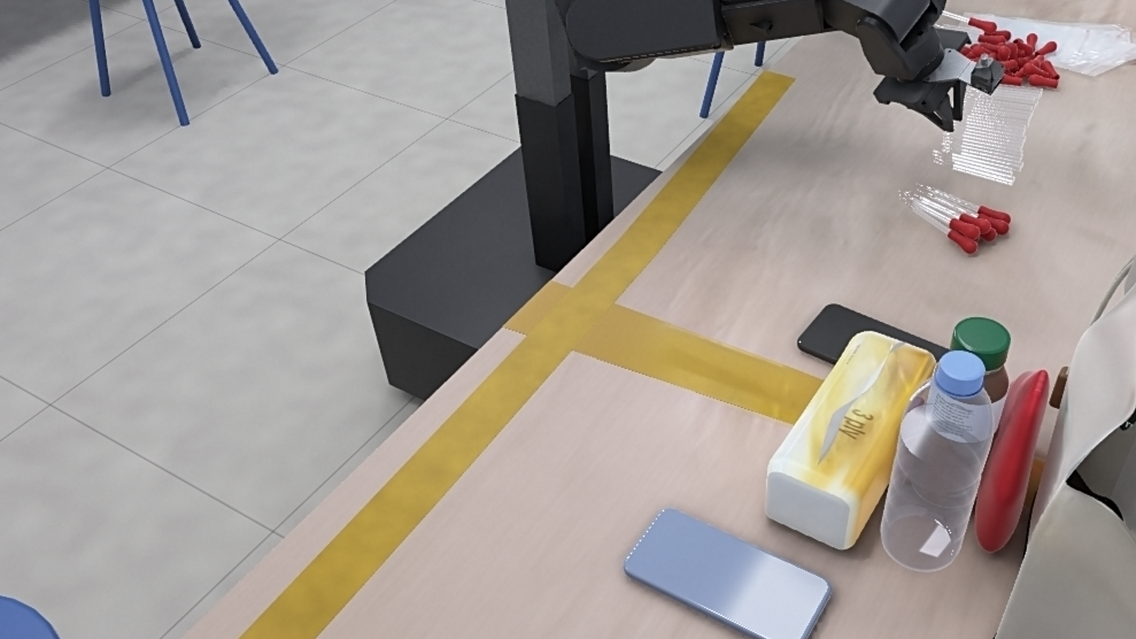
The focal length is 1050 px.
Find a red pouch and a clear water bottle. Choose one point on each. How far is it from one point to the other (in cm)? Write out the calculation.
Red pouch: pixel (1007, 480), depth ≈ 77.7 cm
Clear water bottle: pixel (944, 447), depth ≈ 73.8 cm
Difference across the image ≈ 6.4 cm
Depth difference = 77.7 - 73.8 = 3.9 cm
Total distance = sqrt(difference across the image^2 + depth difference^2) = sqrt(6.4^2 + 3.9^2) = 7.5 cm
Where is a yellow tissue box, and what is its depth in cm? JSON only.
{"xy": [842, 433], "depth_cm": 85.3}
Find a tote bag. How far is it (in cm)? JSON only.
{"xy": [1080, 607], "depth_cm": 68.5}
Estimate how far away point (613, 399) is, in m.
0.987
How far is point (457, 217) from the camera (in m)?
2.034
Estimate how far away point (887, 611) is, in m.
0.813
